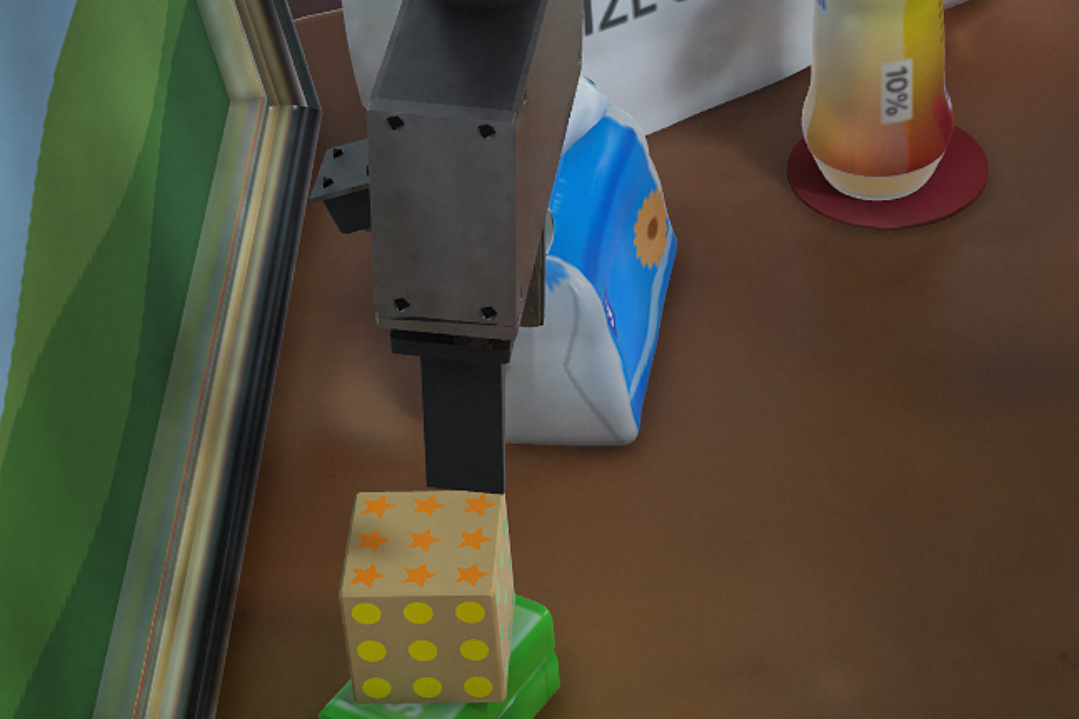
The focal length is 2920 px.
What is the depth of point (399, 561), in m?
1.019
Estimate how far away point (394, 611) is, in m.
1.011
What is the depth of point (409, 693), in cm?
103.5
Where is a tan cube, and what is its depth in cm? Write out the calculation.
Pixel: (432, 546)
Endpoints: (424, 492), (429, 701)
Size in the image = √((429 - 424)² + (701 - 492)²) = 209 px
Real size ≈ 7.4 cm
Depth = focal length · real size / size in the image = 2920 · 7.4 / 209 = 103.4 cm
